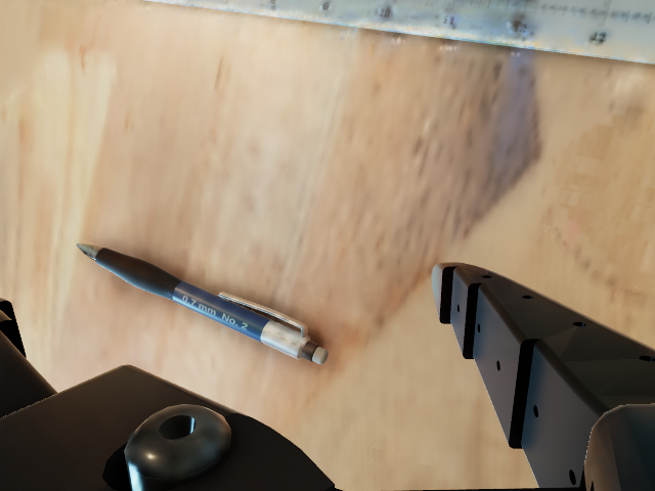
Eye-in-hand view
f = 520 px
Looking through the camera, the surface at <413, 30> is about 7.6 inches away.
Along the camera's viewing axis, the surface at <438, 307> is 3.9 inches out.
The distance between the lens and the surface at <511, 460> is 7.2 inches.
